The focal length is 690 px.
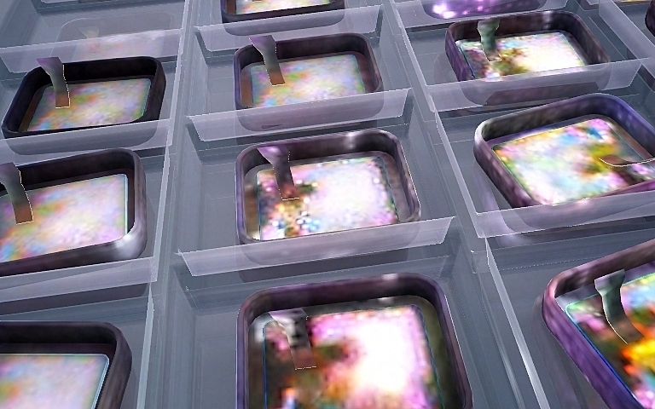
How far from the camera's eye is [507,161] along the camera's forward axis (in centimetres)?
18.9

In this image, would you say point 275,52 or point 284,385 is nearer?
point 284,385

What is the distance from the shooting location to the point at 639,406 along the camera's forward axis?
0.128 metres

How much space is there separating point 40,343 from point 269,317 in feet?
0.171

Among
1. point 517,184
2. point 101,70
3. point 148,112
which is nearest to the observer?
point 517,184

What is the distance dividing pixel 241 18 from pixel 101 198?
93 mm

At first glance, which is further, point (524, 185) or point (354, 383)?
point (524, 185)

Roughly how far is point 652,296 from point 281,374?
0.084 meters

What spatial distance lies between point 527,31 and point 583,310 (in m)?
0.121

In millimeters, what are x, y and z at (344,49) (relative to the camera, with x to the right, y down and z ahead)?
(6, -53, 237)

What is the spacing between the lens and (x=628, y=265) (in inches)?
6.23

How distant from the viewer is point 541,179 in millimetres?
183

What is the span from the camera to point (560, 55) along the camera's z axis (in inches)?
8.86

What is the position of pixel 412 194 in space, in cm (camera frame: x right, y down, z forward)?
(2.1, -0.2, 17.4)

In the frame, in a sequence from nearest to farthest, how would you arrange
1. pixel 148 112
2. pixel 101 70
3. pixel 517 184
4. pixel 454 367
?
pixel 454 367 → pixel 517 184 → pixel 148 112 → pixel 101 70

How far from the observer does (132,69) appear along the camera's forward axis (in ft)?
0.764

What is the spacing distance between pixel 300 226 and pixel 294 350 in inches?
1.51

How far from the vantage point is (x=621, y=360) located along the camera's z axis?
142mm

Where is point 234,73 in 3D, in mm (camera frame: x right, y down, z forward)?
(-29, -42, 219)

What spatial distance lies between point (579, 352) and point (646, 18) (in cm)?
14.8

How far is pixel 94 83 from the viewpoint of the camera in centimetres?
23.2

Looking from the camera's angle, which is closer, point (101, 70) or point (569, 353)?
point (569, 353)

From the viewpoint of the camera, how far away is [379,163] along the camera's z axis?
7.56 inches
